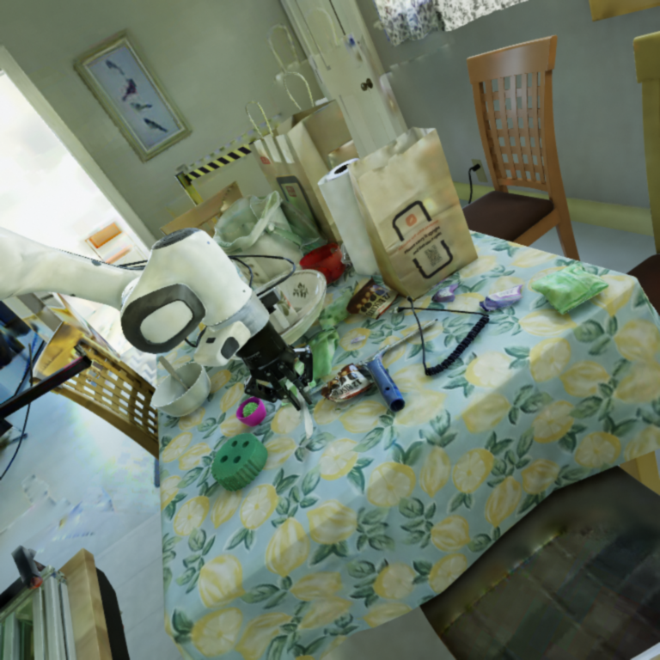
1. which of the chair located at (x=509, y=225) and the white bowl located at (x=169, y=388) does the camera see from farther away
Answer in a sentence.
Comparing the chair located at (x=509, y=225) with the white bowl located at (x=169, y=388), the object at greater depth is the chair.
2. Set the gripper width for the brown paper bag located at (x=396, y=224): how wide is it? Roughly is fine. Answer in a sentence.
From the image, the width of the brown paper bag located at (x=396, y=224) is estimated at 19 centimeters.
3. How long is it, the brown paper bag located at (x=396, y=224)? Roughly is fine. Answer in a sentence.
Measured along its longest side, the brown paper bag located at (x=396, y=224) is about 32 centimeters.
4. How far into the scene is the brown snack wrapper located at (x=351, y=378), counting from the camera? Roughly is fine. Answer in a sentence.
From the viewpoint of this photo, the brown snack wrapper located at (x=351, y=378) is 83 centimeters away.
